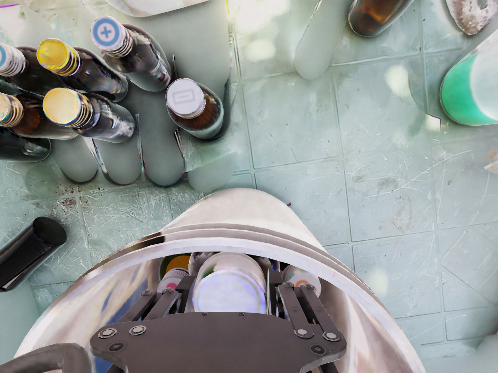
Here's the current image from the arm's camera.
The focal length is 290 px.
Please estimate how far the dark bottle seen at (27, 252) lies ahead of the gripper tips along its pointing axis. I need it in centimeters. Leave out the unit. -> 14.0
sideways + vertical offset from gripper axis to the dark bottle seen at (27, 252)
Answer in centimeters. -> 23.2 to the left, 2.1 down
